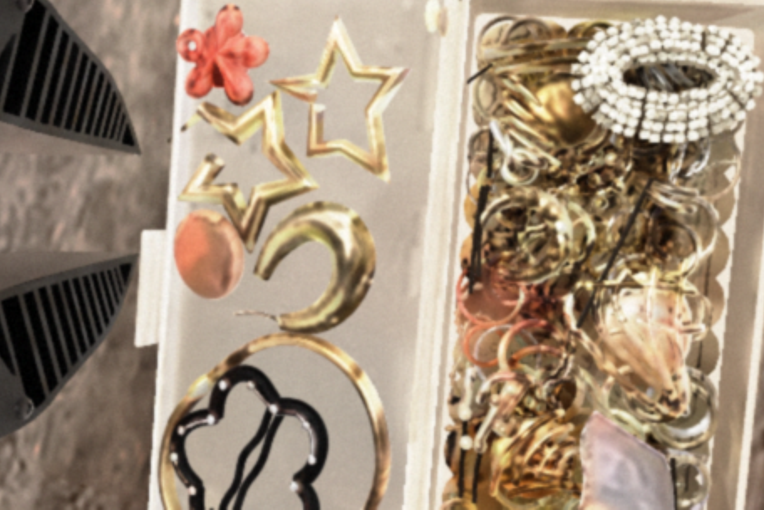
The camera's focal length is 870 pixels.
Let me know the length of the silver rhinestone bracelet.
about 1.6 in
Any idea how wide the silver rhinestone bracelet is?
about 1.1 in
